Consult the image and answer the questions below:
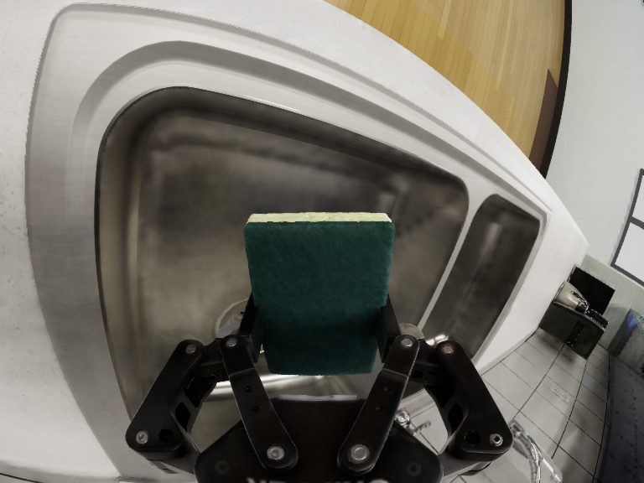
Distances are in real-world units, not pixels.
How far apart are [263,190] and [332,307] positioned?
0.201m

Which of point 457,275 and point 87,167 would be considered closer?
point 87,167

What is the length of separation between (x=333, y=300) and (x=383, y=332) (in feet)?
0.099

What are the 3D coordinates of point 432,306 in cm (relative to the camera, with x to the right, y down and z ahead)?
(15.2, 9.0, 35.8)

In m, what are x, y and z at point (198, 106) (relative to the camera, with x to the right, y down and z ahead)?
(-0.106, -0.115, 0.203)

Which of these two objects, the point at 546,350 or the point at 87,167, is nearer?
the point at 87,167

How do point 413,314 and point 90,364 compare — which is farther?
point 413,314

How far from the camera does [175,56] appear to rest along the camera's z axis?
0.380 feet

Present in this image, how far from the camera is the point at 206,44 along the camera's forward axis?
11.7 cm

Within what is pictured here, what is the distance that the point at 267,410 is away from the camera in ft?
0.266

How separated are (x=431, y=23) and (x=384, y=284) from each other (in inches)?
60.90

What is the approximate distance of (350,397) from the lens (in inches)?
3.71

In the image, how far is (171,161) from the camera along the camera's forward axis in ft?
0.796

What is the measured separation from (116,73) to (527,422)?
1.129 meters

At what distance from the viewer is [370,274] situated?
0.435 feet

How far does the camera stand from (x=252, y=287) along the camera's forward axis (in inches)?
5.34

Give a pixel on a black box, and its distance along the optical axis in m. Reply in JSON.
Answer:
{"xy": [557, 317], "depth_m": 1.055}

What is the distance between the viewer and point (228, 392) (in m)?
0.385
